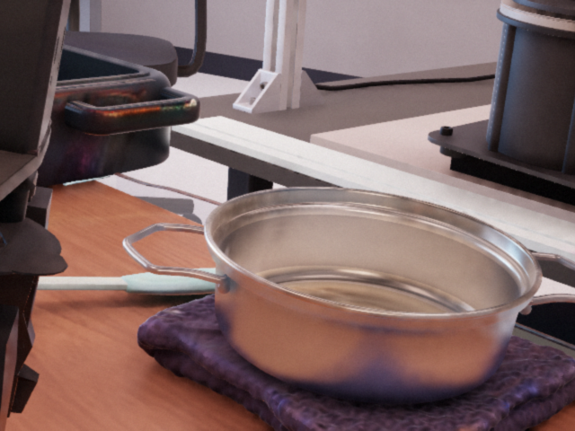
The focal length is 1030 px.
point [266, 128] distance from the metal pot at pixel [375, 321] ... 412 millimetres
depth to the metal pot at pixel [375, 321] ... 260 millimetres
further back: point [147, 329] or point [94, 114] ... point [94, 114]
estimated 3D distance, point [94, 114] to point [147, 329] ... 187 millimetres
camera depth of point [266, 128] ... 662 millimetres
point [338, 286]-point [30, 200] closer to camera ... point [30, 200]
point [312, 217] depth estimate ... 347 millimetres
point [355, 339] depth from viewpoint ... 266 millimetres
